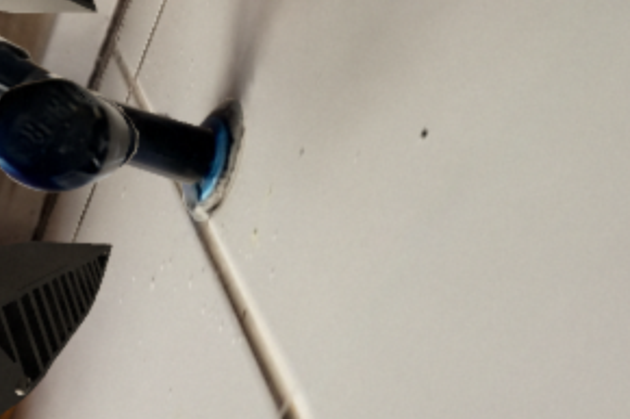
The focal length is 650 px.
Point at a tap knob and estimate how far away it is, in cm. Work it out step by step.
Location: (74, 131)
Edge pixels: (61, 78), (61, 191)
Span in pixels = 191 - 78 = 113 px
Real span ≈ 2.8 cm
Distance from the camera = focal length · real span / span in pixels = 650 · 2.8 / 113 = 16.1 cm
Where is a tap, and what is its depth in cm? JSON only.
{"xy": [209, 176], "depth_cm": 22.3}
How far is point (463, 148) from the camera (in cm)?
12.8
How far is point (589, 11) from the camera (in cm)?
11.1
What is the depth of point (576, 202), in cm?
10.3
